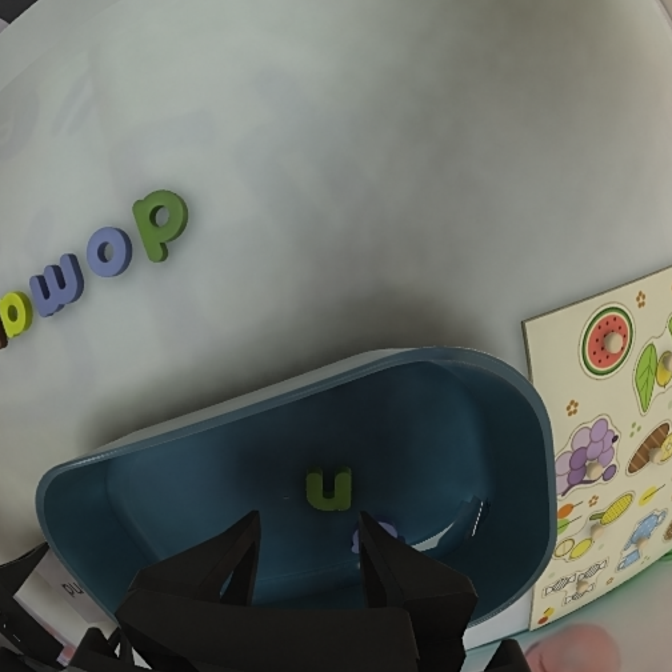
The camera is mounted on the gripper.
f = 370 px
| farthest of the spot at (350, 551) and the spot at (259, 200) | The spot at (350, 551). |
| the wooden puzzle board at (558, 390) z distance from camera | 175 mm. |
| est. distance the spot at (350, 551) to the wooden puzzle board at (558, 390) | 151 mm. |
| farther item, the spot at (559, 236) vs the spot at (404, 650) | The spot at (559, 236). |
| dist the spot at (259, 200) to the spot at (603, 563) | 366 mm. |
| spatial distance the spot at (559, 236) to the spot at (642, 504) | 226 mm. |
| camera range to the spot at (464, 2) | 136 mm. |
